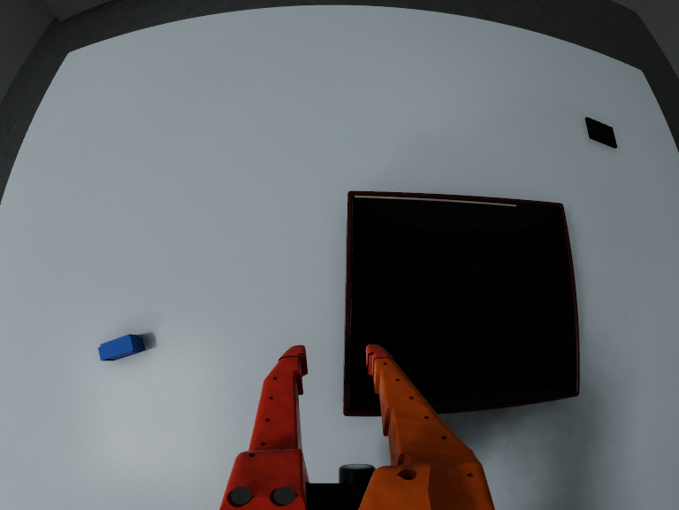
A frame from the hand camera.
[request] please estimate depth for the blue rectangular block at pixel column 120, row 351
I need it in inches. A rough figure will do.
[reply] 7 inches
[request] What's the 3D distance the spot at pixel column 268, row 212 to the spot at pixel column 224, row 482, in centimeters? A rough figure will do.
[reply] 19 centimeters
